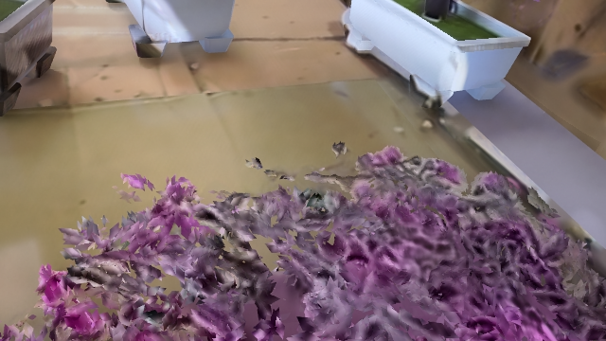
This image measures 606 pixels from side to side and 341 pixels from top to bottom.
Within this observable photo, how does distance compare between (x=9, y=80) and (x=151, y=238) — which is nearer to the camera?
(x=151, y=238)

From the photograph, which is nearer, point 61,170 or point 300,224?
point 300,224

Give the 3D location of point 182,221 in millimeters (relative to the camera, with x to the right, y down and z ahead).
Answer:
(-34, 14, 159)

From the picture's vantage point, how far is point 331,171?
0.842 feet

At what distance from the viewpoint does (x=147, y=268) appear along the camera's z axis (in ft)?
0.456

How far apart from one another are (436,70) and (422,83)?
14 millimetres

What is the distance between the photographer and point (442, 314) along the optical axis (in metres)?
0.152

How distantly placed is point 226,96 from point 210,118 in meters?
0.024

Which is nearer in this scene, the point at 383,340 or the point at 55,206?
the point at 383,340

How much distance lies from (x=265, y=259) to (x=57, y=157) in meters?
0.099

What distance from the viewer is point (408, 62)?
1.076 feet

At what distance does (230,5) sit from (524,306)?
0.215 meters

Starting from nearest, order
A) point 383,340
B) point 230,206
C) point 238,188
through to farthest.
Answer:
point 383,340
point 230,206
point 238,188

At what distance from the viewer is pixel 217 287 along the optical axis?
0.432 feet

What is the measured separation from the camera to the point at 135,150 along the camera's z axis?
0.245 meters

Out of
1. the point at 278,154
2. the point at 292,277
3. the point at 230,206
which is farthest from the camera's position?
the point at 278,154

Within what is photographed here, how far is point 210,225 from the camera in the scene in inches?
5.46

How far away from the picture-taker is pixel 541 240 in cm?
19.6

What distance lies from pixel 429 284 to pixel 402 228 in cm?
5.1

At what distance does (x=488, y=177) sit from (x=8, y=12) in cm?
22.4

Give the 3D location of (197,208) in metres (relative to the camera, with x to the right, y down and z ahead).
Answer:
(-0.026, 0.009, 0.135)

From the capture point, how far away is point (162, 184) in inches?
9.08

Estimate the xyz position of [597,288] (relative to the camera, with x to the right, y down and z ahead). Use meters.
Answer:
(0.105, 0.042, 0.199)
